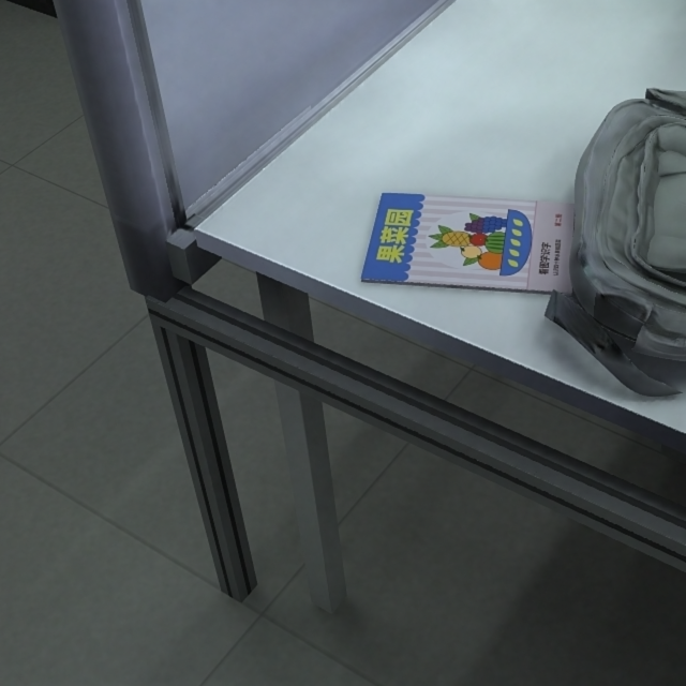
From the camera, how far is the surface at <541, 50>? Give it in m.
About 1.47 meters from the camera.
What depth does the camera see the surface at <182, 608> at? Give it in m.
It's about 1.80 meters away.
What's the depth to the surface at <421, 324>? Give it in m.
I'd say 1.14 meters.
Given the surface at <424, 422> and the surface at <391, 612>, return the one closer to the camera.
I'd say the surface at <424, 422>.
Estimate depth: the surface at <375, 258>. Give it in m.
1.21 meters.
